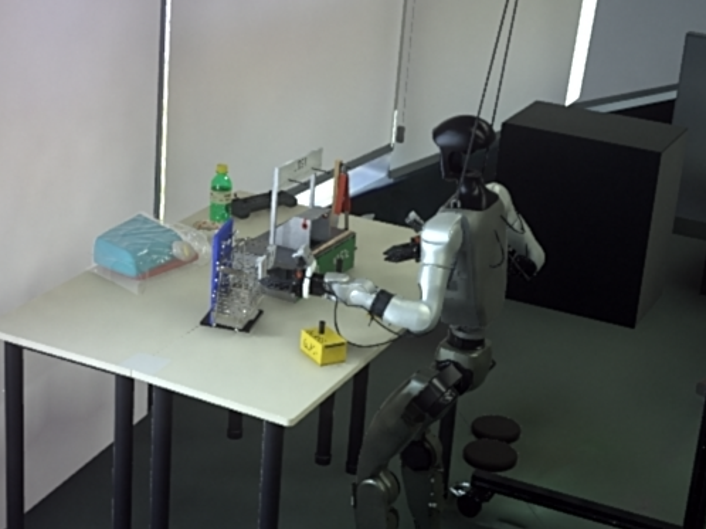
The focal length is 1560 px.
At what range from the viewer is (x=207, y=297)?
3.763m

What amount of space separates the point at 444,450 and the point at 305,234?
0.928 m

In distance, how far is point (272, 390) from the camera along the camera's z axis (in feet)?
10.862

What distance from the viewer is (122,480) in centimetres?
350.2

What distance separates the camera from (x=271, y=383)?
131.59 inches

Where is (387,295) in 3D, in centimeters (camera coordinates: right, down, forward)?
(7.6, 6.9, 343.9)

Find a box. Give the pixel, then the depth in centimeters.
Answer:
[321,342], 343.4 centimeters

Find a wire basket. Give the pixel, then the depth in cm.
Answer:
(243, 309), 360.3 cm

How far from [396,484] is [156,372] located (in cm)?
72.9

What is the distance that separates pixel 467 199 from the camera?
3.525 m

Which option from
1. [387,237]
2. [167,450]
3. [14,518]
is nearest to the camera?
[167,450]

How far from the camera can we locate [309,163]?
385.9 centimetres

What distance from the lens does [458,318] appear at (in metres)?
3.603

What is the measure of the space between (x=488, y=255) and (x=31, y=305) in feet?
3.506

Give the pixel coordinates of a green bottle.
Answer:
(220,207)

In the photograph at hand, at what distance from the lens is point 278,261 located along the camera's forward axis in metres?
3.748

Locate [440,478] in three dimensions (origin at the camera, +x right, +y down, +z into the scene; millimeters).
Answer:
(225, 552, 4020)

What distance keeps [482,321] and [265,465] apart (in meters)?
0.630

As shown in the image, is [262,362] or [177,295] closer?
[262,362]

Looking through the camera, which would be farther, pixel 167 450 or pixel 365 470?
pixel 365 470
